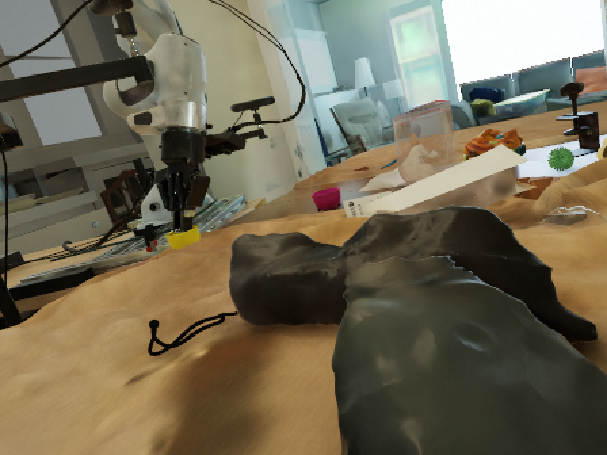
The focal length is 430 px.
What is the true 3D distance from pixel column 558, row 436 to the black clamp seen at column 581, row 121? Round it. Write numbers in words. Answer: Seventy-seven centimetres
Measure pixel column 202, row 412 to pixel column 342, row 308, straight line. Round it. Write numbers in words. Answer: Twelve centimetres
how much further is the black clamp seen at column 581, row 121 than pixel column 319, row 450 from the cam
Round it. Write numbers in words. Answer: Fifty-one centimetres
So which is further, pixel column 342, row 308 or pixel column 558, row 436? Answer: Pixel column 342, row 308
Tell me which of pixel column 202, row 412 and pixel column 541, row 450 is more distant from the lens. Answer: Pixel column 202, row 412
